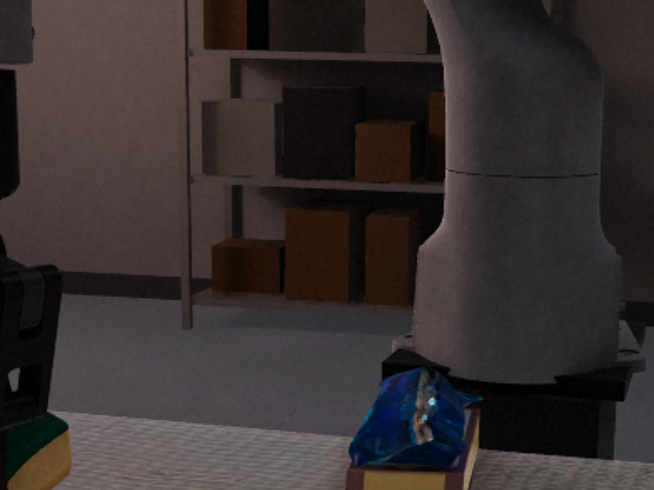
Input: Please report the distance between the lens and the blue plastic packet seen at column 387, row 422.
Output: 0.62 metres
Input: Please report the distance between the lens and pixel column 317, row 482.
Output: 0.66 metres
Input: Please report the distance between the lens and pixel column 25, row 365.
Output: 0.45 metres
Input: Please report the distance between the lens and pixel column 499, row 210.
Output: 0.83 metres
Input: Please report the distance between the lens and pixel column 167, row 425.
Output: 0.76 metres
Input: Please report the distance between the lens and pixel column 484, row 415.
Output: 0.84 metres
